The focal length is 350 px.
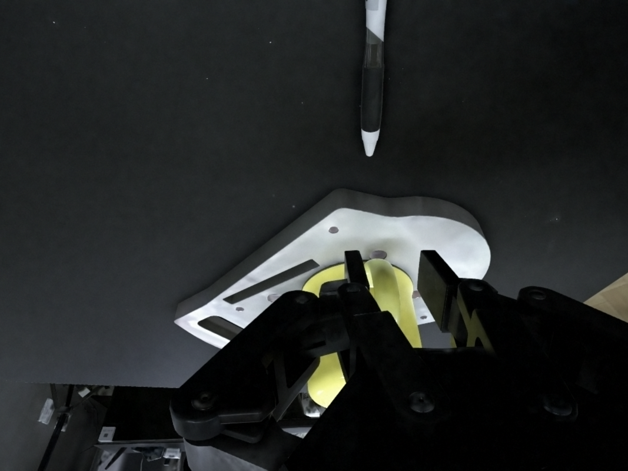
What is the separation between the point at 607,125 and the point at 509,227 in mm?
92

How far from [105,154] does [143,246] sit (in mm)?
89

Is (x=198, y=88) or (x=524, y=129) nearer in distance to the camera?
(x=198, y=88)

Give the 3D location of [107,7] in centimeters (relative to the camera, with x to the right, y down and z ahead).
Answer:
(-9.2, -10.1, 15.9)

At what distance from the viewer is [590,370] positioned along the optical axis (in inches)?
4.01

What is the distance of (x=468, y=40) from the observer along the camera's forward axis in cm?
17.1

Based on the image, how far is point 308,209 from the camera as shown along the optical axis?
0.841 feet

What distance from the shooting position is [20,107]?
7.61 inches

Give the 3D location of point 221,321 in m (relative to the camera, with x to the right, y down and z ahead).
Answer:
(-0.097, 0.090, 0.373)

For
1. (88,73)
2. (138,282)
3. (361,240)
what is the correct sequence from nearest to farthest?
(88,73) < (361,240) < (138,282)

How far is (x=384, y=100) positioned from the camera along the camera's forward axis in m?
0.194

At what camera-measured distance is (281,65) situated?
0.179 metres

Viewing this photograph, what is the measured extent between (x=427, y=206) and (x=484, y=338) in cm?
15.6

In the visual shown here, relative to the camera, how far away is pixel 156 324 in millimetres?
383

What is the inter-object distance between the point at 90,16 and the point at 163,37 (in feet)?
0.103

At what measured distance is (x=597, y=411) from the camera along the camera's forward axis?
75 mm

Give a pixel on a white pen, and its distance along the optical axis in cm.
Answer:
(372, 39), 16.2 cm

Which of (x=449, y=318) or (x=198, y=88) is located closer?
(x=449, y=318)
